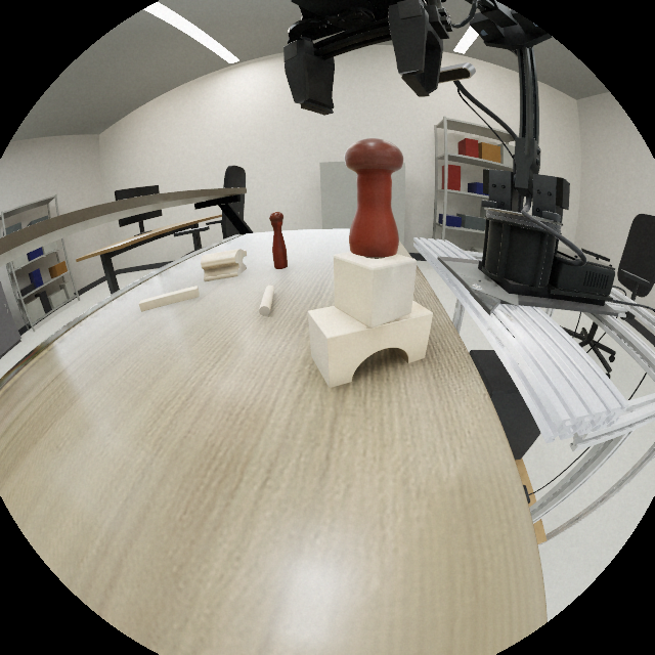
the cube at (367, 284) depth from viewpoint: 10.4cm
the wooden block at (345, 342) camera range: 11.3cm
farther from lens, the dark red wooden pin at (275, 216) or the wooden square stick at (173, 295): The dark red wooden pin
